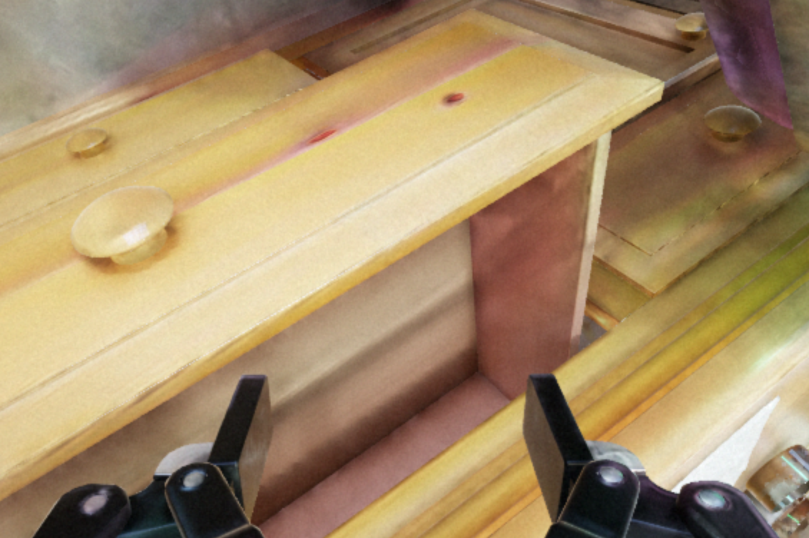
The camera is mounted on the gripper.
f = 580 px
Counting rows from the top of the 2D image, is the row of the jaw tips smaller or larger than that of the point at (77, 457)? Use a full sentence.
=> The row number is smaller for the jaw tips.
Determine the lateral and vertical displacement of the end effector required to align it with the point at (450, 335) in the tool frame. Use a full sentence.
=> The alignment correction needed for the point at (450, 335) in the gripper's frame is 2.3 inches to the right and 7.3 inches down.
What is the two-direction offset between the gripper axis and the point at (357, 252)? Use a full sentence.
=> Aligning the claw with the point at (357, 252) in the gripper frame takes 0.6 inches to the left and 0.4 inches up.
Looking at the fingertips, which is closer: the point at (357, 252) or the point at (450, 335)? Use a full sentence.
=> Relative to the fingertips, the closer of the point at (357, 252) and the point at (450, 335) is the point at (357, 252).
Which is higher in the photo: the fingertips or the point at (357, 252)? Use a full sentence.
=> The point at (357, 252) is higher in the photo.
